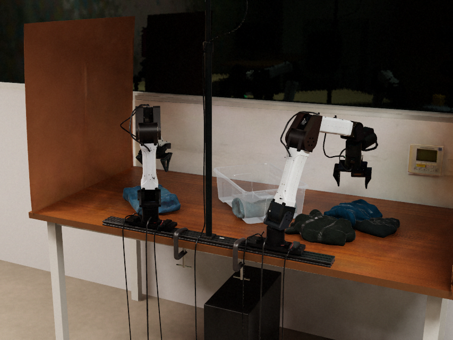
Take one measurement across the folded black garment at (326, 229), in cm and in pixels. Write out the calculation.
True size ~ 22.9 cm
Edges: (294, 219), (354, 239)
Apparent size = sqrt((354 - 294)**2 + (239 - 219)**2) = 63 px
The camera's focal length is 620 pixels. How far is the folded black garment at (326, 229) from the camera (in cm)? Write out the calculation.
Depth = focal length * true size / apparent size = 620 * 22.9 / 63 = 225.4 cm
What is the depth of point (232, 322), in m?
2.426
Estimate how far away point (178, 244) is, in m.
2.252
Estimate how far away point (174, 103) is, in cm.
305.7
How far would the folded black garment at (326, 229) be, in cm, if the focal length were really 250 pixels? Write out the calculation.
Depth = focal length * true size / apparent size = 250 * 22.9 / 63 = 90.9 cm
